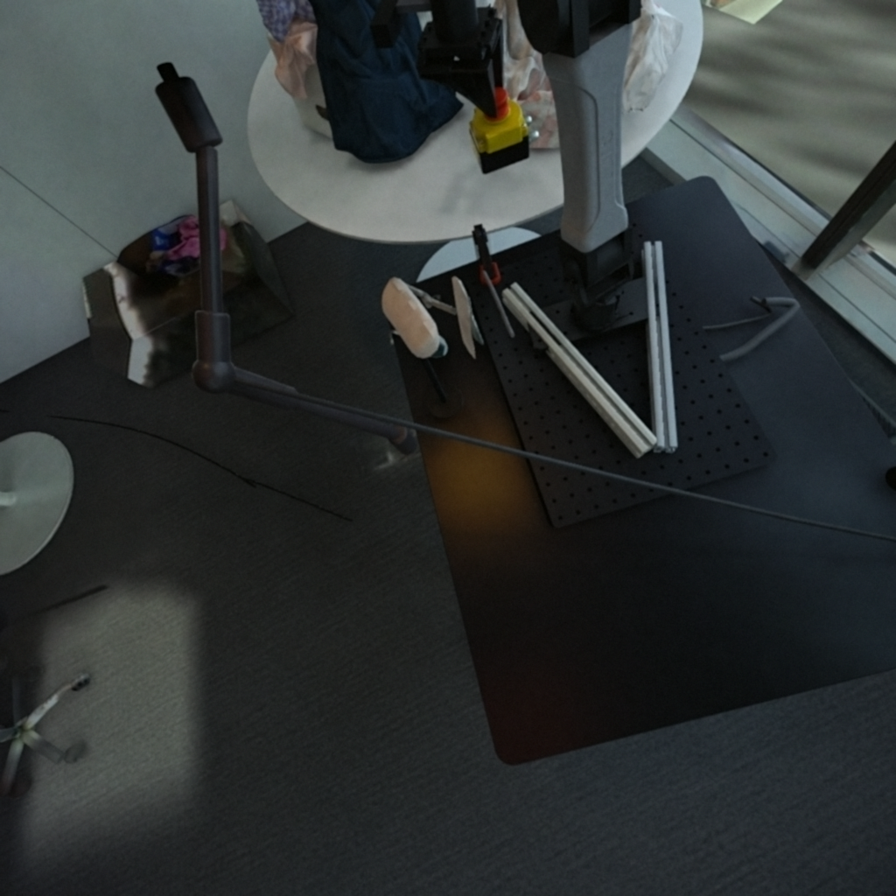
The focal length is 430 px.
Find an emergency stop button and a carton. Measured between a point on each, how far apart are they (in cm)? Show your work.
Emergency stop button: pixel (514, 138), depth ≈ 65.0 cm
Carton: pixel (115, 301), depth ≈ 174.3 cm
Gap across the image ≈ 146.3 cm
Depth gap = 174.3 - 65.0 = 109.3 cm
Distance = √(gap across the image² + depth gap²) = √(146.3² + 109.3²) = 182.6 cm
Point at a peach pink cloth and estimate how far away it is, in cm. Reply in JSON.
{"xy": [293, 57], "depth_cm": 77.1}
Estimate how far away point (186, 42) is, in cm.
135.9
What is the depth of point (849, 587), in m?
0.516
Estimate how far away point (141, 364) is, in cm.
177.9
